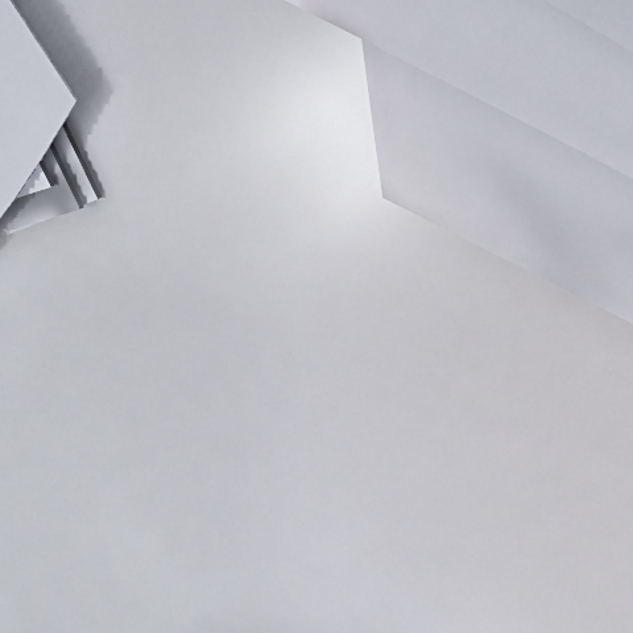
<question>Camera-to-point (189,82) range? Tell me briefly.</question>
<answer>Relative to the camera, point (189,82) sits at a depth of 305 mm.</answer>
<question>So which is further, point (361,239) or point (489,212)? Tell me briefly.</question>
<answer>In this photo, of point (361,239) and point (489,212), the more distant one is point (361,239).</answer>
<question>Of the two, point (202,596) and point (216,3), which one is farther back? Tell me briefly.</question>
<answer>Of the pair point (202,596) and point (216,3), the one farther out is point (202,596).</answer>
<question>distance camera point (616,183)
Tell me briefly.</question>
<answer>From where the picture was taken, point (616,183) is about 191 mm away.</answer>
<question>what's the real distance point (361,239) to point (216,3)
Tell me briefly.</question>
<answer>A straight line from point (361,239) to point (216,3) would be 49 mm long.</answer>
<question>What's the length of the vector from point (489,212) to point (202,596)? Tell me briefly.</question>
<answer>From point (489,212) to point (202,596) it is 206 mm.</answer>
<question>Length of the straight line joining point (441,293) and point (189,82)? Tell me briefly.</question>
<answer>The segment joining point (441,293) and point (189,82) has a length of 64 mm.</answer>
